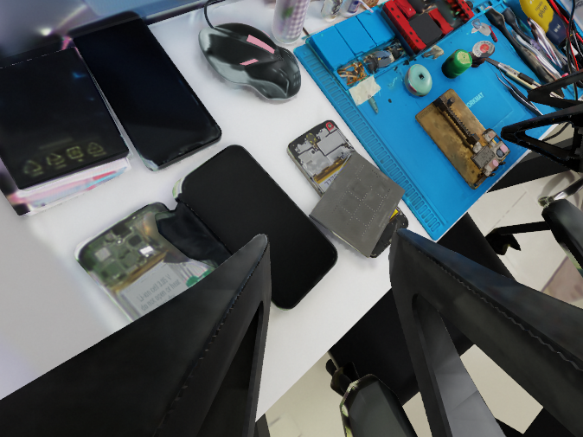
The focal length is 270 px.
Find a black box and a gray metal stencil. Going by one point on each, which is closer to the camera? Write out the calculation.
Black box: at (26, 110), depth ≈ 22.8 cm
Gray metal stencil: at (348, 198), depth ≈ 29.5 cm
Compare the depths: 22.8 < 29.5
Answer: black box
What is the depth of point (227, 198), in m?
0.257
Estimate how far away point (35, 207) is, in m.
0.222
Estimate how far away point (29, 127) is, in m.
0.226
